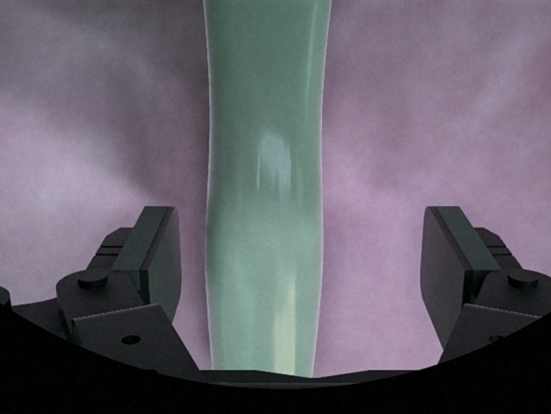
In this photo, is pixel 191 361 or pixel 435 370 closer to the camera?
pixel 435 370

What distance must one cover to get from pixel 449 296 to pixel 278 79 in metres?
0.05

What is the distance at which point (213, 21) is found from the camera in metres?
0.14

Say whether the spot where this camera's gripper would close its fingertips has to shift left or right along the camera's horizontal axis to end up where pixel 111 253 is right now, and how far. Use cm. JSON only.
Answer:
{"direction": "left", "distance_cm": 3.8}

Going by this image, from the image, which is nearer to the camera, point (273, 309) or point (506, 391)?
point (506, 391)

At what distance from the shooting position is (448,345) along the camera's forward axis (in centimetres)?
9.9

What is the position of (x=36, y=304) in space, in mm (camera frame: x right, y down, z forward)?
(-41, 17, 132)

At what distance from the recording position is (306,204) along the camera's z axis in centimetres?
15.4

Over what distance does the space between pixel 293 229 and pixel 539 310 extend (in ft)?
0.18

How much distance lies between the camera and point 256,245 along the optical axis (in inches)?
6.20

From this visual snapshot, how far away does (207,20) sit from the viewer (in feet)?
0.47

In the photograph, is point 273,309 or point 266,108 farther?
point 273,309

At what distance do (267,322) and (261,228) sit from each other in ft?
0.09

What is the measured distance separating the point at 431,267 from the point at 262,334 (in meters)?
0.04

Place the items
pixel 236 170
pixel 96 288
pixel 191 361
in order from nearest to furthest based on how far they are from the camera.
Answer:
pixel 191 361, pixel 96 288, pixel 236 170

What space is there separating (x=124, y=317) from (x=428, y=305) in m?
0.08

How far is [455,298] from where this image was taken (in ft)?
0.47

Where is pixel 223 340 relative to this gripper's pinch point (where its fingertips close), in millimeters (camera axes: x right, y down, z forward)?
(-18, 21, 7)

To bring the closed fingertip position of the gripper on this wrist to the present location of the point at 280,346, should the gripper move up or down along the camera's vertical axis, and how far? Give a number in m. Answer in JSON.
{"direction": "down", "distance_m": 0.022}

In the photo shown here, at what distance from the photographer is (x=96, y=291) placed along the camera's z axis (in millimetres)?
125

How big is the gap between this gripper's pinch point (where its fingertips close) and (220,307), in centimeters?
2.2

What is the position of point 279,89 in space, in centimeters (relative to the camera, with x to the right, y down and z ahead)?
(0.1, -2.2, 14.2)

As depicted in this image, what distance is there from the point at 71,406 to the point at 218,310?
0.512 ft

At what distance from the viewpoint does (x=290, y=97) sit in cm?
14.3

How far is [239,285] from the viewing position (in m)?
0.16

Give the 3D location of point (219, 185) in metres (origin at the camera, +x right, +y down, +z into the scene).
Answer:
(-0.011, -0.004, 0.153)

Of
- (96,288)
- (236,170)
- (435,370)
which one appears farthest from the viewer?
(236,170)
